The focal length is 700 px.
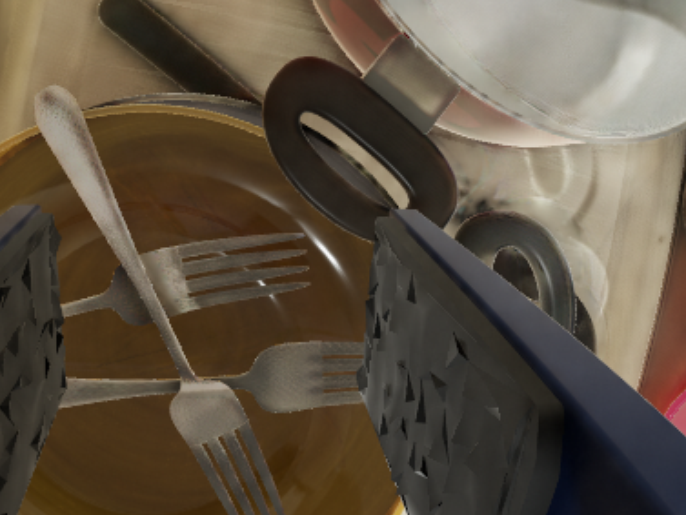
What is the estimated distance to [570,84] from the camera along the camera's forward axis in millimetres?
376

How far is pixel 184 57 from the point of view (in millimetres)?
321

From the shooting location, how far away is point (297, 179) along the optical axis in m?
0.236

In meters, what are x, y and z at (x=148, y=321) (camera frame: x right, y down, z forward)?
(-0.071, 0.023, 0.248)

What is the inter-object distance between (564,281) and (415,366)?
0.234 m

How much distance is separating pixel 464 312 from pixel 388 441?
2.6 cm

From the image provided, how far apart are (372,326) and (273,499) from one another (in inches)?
7.28

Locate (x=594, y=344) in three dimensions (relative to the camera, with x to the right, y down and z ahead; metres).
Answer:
(0.136, 0.044, 0.357)

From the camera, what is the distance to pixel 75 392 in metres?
0.234

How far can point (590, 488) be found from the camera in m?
0.039

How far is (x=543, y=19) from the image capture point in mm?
370

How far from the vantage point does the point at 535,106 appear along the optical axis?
0.372 metres

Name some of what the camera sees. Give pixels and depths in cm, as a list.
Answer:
- metal fork (273, 384): 25.3 cm

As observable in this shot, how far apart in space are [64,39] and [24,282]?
29.0 cm

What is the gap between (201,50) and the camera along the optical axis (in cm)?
32.6
